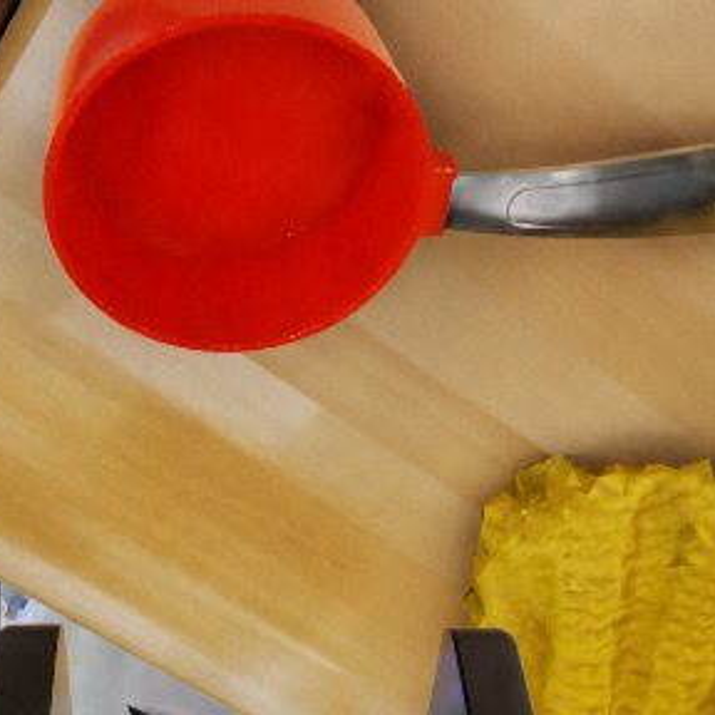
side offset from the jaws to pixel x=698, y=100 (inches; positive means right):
4
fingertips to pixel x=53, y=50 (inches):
6
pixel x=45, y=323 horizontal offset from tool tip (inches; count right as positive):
-2
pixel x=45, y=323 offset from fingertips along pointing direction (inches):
6
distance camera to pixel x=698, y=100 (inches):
9
